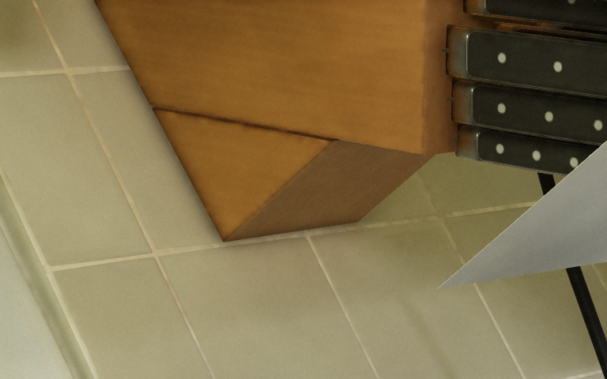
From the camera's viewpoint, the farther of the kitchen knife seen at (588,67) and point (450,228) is point (450,228).
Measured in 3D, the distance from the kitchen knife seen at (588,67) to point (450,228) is 0.30 meters.
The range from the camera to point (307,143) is 1.14 meters.
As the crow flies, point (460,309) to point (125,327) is 0.24 meters.
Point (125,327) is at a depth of 1.12 meters.
